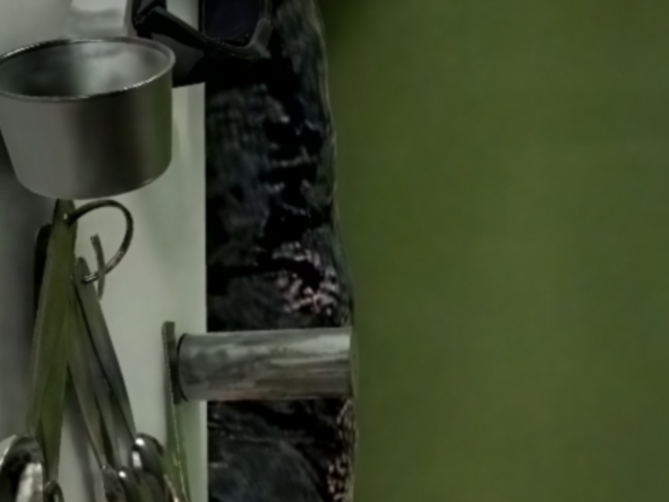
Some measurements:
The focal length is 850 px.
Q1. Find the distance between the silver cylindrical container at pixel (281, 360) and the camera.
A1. 15 inches.

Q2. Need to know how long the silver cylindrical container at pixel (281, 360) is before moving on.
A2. 3 inches.

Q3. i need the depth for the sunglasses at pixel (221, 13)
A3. 17 inches.

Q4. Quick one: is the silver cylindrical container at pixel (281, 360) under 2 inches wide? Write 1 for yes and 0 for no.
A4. 1

